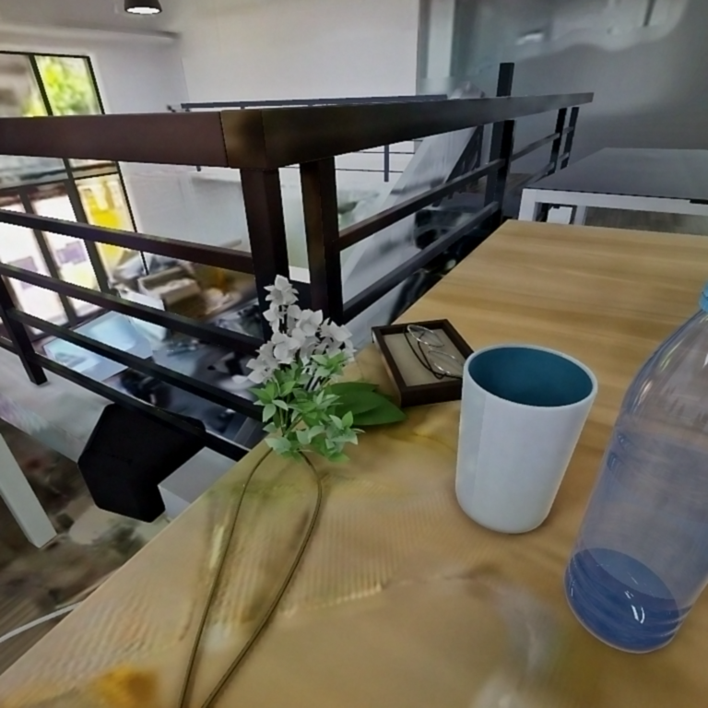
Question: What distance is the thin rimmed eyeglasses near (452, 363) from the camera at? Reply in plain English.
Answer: Close to 47.0 centimetres.

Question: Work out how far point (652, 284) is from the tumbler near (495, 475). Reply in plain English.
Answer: About 60.7 centimetres.

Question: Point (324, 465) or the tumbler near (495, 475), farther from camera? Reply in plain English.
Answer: That's point (324, 465).

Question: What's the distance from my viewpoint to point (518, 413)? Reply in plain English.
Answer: Looks like 25.3 centimetres.

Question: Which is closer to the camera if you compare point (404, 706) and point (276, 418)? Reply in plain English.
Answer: Looks like point (404, 706).

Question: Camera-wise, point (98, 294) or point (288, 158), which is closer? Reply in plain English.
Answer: Point (288, 158), by the look of it.

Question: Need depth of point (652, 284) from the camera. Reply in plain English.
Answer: I'd say 70.7 centimetres.

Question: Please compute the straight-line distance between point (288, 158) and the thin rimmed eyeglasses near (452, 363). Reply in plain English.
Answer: Somewhere around 43.7 centimetres.

